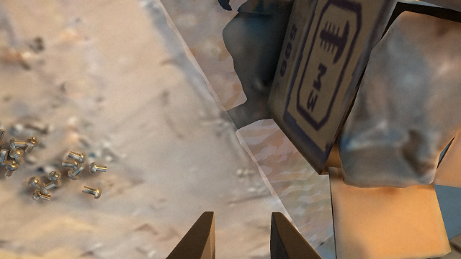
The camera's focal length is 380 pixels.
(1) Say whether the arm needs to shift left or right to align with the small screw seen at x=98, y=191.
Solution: left
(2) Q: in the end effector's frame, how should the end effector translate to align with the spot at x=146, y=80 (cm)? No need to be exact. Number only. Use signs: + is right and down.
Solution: (-4, -3)
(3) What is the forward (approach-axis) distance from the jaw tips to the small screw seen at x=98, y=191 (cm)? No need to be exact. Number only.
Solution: 5
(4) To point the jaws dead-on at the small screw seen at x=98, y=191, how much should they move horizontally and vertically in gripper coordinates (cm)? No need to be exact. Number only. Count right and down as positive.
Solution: (-6, 2)
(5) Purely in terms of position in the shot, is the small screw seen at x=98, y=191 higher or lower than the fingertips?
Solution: higher
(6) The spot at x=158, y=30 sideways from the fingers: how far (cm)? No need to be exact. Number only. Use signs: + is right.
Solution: -3
